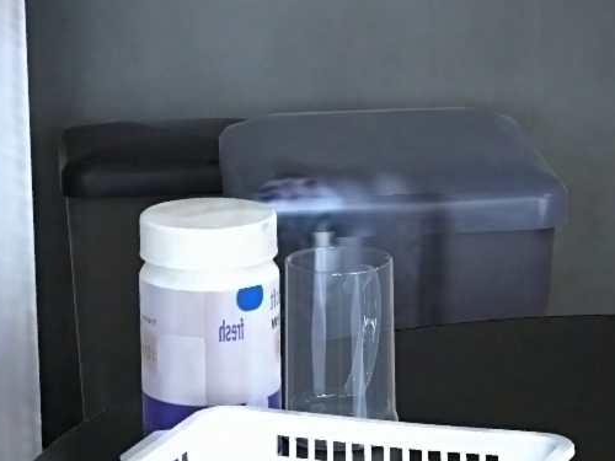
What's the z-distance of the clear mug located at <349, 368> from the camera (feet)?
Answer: 8.0 feet
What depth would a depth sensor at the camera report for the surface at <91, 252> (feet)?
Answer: 13.6 feet
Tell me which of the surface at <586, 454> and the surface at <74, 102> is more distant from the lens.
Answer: the surface at <74, 102>
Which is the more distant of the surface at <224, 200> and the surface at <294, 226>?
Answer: the surface at <294, 226>
